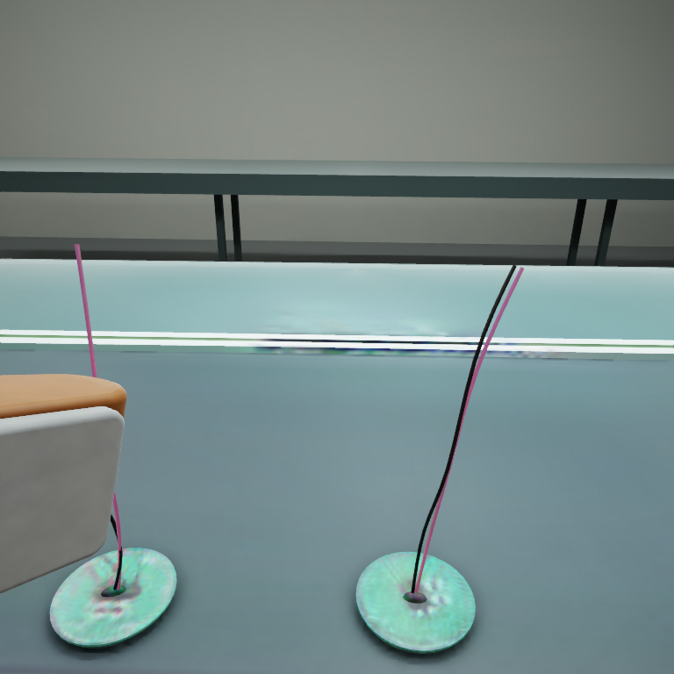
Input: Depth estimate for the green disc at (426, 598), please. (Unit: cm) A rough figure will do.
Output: 26cm
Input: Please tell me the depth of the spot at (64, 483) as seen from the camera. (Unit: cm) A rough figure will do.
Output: 7cm
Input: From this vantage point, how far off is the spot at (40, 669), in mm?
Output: 234mm
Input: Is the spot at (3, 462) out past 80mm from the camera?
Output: no
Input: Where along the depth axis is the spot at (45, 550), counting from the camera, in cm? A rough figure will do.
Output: 7cm
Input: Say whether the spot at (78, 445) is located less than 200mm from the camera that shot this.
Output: yes
